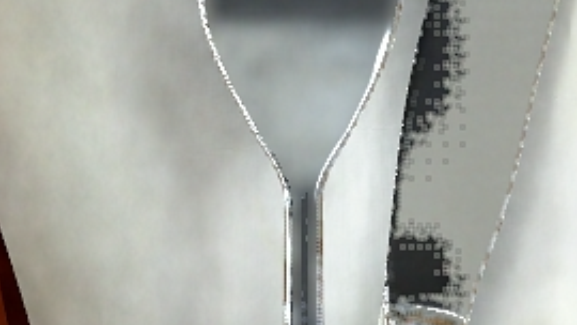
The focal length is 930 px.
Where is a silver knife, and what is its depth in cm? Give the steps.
Position in the image: (498, 7)
Edge pixels: (398, 149), (512, 179)
Size in pixels = sqrt((512 - 398)^2 + (179 - 149)^2) = 118 px
Physical size: about 1.9 cm
Distance from the camera = focal length * physical size / size in pixels = 930 * 1.9 / 118 = 15.0 cm
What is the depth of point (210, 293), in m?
0.157
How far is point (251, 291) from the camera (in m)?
0.157
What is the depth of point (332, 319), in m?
0.158
